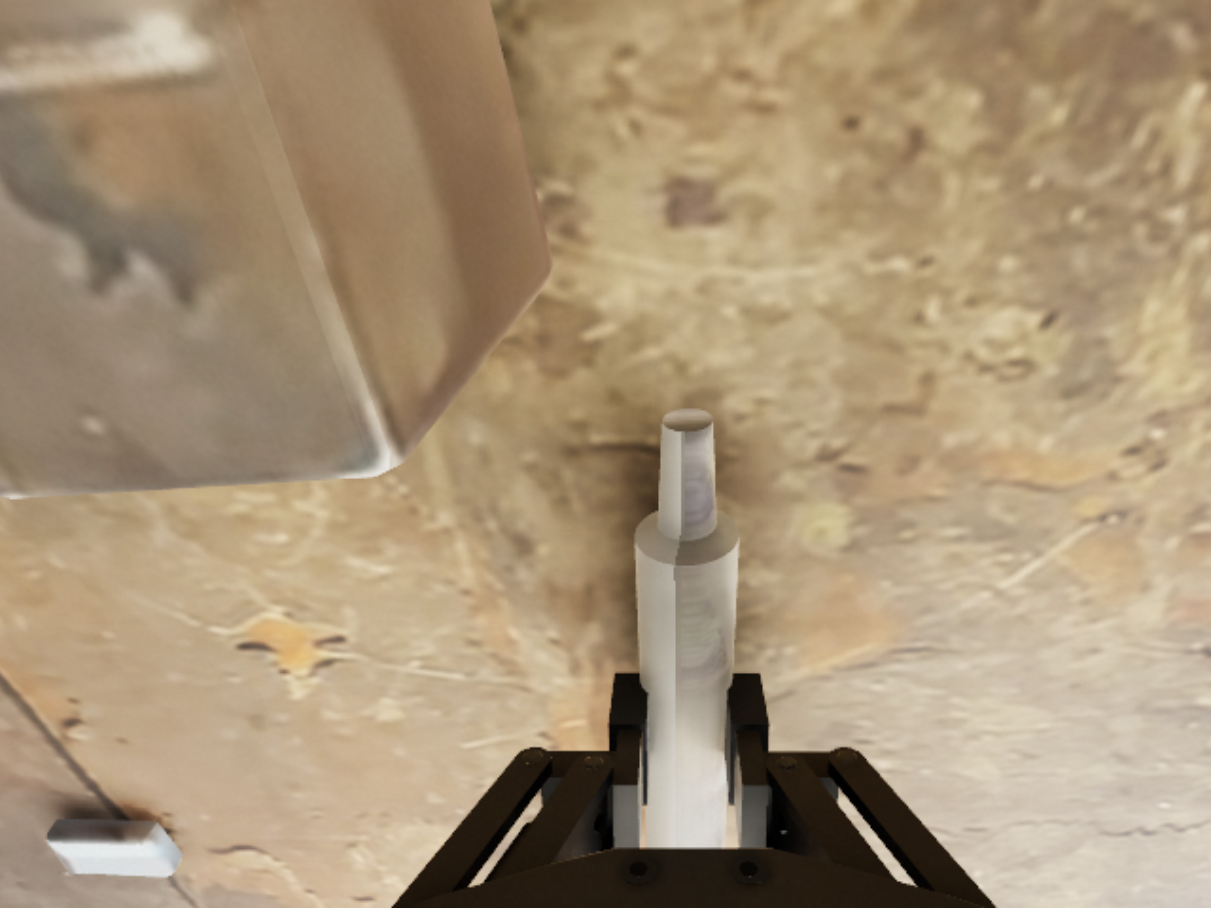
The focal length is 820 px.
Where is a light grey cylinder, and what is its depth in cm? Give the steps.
Location: (666, 574)
Edge pixels: (638, 628), (733, 628)
Size in pixels = 733 − 638 = 95 px
Real size ≈ 1.7 cm
Depth = focal length × real size / size in pixels = 820 × 1.7 / 95 = 14.7 cm
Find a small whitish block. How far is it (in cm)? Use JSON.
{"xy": [97, 842], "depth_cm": 21.9}
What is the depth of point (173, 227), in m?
0.064
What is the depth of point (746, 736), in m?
0.147
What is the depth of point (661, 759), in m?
0.165
